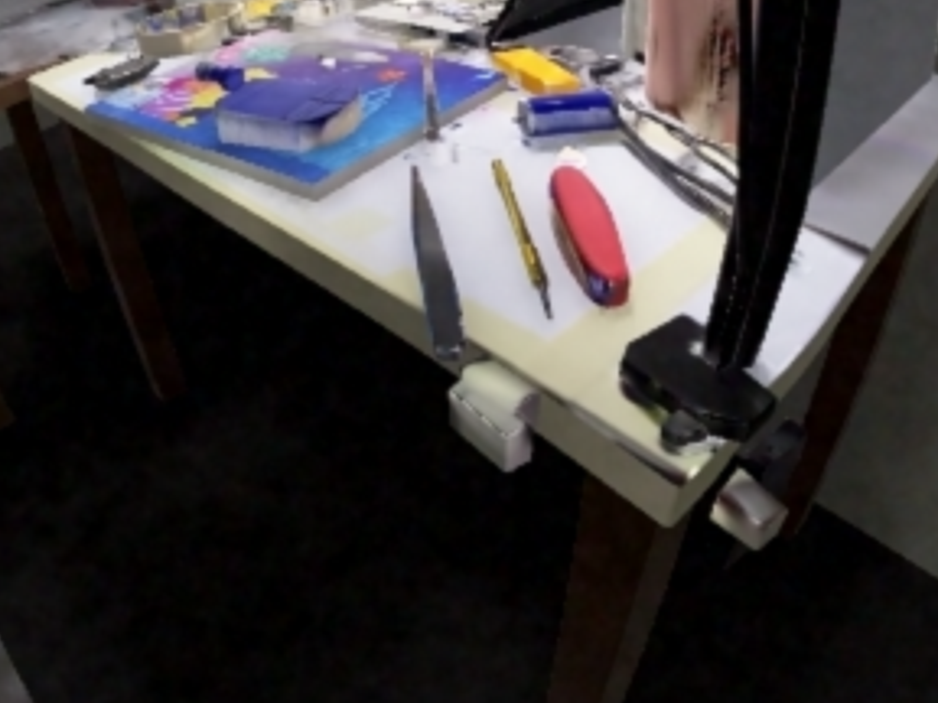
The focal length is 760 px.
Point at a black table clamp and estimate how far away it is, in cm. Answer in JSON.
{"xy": [698, 385], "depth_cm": 19.7}
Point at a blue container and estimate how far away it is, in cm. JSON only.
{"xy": [255, 122], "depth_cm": 32.9}
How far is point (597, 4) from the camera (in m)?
0.510
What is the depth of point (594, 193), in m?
0.275
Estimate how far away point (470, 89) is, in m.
0.374
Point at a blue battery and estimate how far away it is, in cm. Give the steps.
Pixel: (584, 118)
Edges: (511, 119), (618, 109)
Size in pixels = sqrt((618 - 511)^2 + (119 - 109)^2) = 107 px
True size: about 5.0 cm
Distance = focal length * true size / size in pixels = 760 * 5.0 / 107 = 35.5 cm
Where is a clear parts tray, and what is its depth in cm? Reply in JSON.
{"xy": [379, 4], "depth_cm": 47.0}
